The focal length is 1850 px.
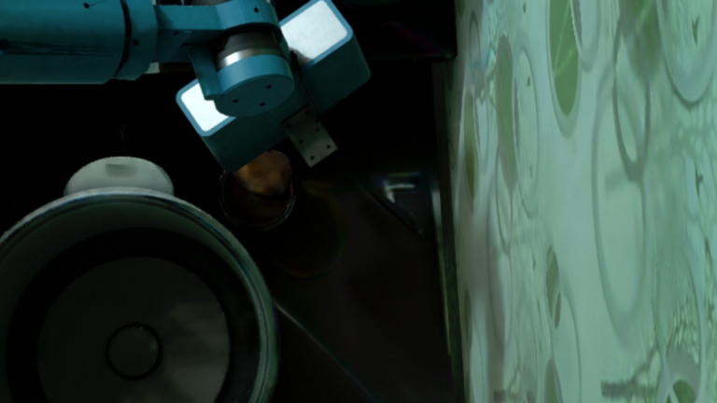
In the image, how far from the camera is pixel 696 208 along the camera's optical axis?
2.589ft

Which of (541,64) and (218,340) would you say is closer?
(541,64)

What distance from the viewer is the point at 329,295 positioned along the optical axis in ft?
5.355

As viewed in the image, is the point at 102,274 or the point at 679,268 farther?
the point at 102,274

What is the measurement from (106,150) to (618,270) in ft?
2.527

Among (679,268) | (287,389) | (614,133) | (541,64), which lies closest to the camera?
(679,268)

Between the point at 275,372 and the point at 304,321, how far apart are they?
0.223 meters

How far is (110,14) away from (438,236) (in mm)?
539

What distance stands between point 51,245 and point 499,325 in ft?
1.222

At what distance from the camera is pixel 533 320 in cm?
124.9

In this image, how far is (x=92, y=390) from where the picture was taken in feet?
5.048

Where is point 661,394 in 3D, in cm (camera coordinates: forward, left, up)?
(87.6, -14.3, -9.1)

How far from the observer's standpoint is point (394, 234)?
1641 mm

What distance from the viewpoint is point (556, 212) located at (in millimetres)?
1135

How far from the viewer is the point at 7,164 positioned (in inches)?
64.23

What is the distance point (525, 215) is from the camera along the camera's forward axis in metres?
1.261

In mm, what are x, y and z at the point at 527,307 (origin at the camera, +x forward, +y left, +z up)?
(1275, -116, -73)

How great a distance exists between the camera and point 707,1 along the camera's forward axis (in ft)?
2.474

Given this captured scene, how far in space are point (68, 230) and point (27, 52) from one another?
0.364 meters

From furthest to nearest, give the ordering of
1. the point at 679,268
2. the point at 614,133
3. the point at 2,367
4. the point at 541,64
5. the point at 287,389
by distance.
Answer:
the point at 287,389
the point at 2,367
the point at 541,64
the point at 614,133
the point at 679,268

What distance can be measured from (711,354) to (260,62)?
1.732 feet

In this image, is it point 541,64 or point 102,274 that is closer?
point 541,64

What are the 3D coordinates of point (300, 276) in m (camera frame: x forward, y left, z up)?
(1.633, 0.051, -0.066)
